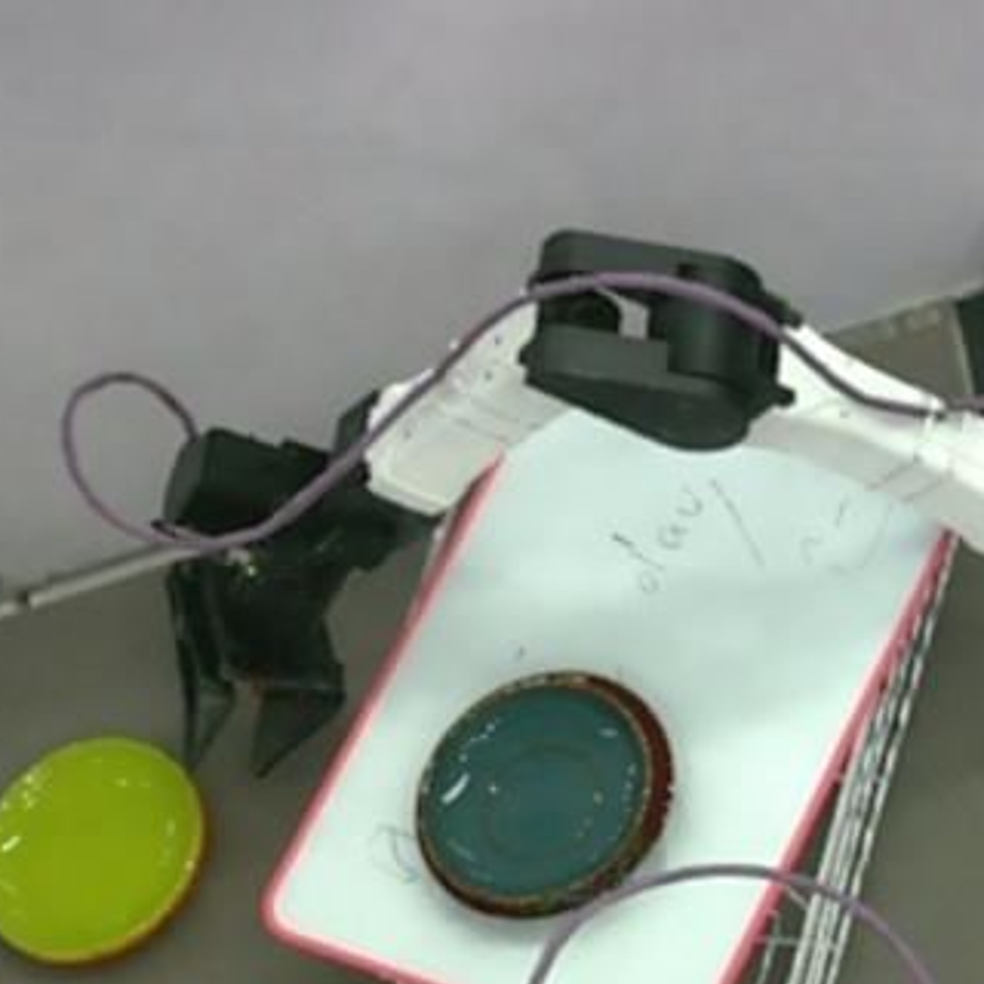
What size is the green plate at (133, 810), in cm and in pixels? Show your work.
True size ≈ 15.1 cm
Edges: (3, 934), (174, 763)
Size in the image = √((174 − 3)² + (934 − 763)²) = 242 px
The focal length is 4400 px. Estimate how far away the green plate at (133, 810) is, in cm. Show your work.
Depth = focal length × true size / size in the image = 4400 × 15.1 / 242 = 274.5 cm
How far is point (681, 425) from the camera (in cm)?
238.5
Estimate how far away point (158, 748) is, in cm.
280.2
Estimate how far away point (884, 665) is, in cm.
252.7
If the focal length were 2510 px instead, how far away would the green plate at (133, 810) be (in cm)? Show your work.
Depth = focal length × true size / size in the image = 2510 × 15.1 / 242 = 156.6 cm
